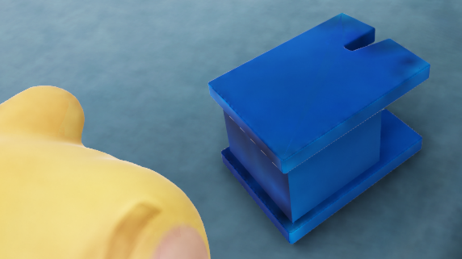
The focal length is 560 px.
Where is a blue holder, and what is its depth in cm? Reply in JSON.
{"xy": [307, 171], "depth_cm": 24.1}
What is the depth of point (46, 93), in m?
0.187
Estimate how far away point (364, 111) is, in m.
0.241
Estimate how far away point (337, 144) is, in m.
0.246
